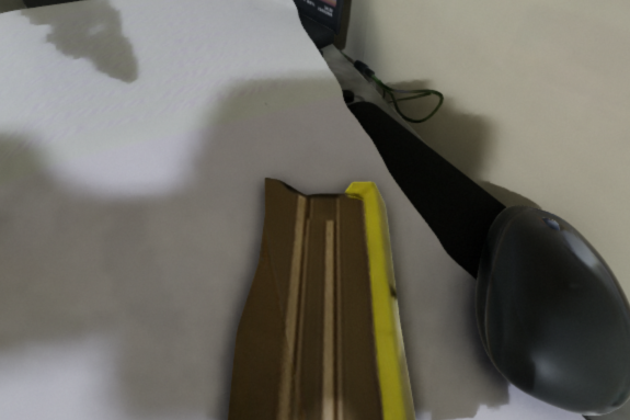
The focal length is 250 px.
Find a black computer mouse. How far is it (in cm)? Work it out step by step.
Pixel: (553, 301)
Endpoints: (484, 347), (617, 280)
Size in pixels = √((617 − 484)² + (347 − 280)²) = 149 px
Actual size ≈ 6.4 cm
Depth = focal length × actual size ÷ size in pixels = 250 × 6.4 ÷ 149 = 10.7 cm
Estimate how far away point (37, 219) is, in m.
0.150
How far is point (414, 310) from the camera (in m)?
0.127
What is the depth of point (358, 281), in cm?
12.8
